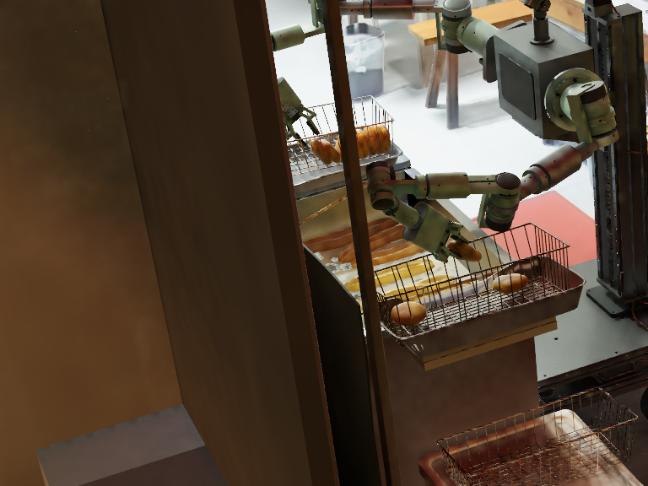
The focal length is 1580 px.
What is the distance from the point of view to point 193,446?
16.448 ft

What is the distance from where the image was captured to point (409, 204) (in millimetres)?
4828

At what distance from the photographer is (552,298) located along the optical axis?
3.836 metres

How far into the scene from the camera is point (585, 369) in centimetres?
448.1

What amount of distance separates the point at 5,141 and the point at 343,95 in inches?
61.84

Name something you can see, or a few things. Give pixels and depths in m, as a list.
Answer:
- fried cake (456,245): 3.887 m
- brown wire basket (567,245): 3.866 m

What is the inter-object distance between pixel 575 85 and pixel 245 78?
124.6cm

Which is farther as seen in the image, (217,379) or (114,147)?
(114,147)

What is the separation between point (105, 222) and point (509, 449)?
1484 millimetres

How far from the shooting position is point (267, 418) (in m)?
3.921

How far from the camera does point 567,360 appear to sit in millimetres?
4510

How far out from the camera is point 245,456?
436.8 centimetres

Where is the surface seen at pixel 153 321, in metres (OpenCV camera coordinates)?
(-0.548, 0.250, 5.073)

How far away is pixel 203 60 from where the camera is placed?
3491 millimetres

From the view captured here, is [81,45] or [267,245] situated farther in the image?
[81,45]

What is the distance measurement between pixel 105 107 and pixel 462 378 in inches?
54.70

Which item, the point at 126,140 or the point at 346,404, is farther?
the point at 126,140

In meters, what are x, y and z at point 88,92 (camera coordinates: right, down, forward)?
(-0.698, -0.446, 4.684)
